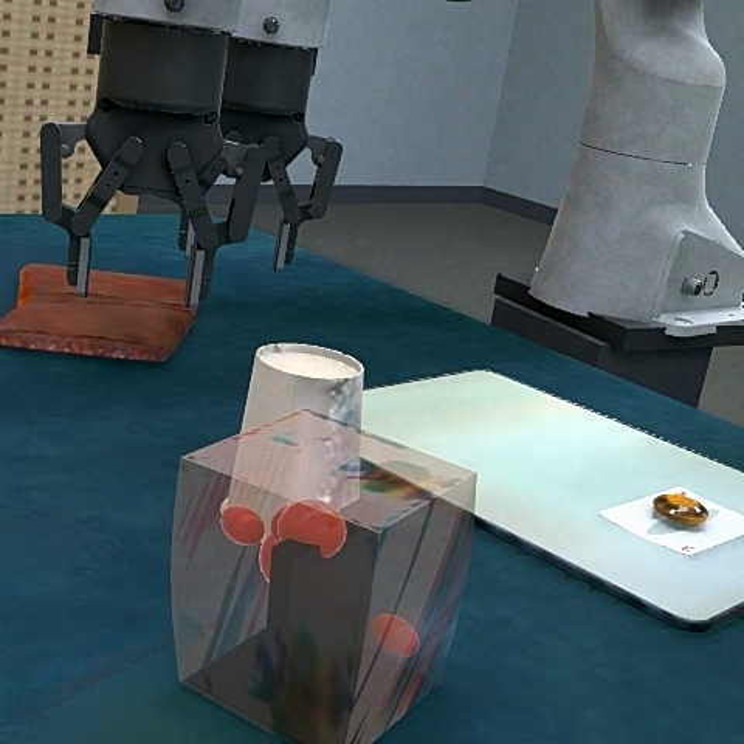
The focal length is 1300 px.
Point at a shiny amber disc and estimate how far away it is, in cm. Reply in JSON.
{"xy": [662, 504], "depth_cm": 71.9}
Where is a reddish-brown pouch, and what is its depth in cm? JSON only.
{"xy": [82, 323], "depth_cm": 90.0}
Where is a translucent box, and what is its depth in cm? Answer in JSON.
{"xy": [273, 527], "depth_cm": 45.7}
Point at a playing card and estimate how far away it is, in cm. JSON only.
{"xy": [634, 516], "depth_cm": 72.0}
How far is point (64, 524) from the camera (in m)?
0.627
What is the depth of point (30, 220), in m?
1.246
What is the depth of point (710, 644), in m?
0.601
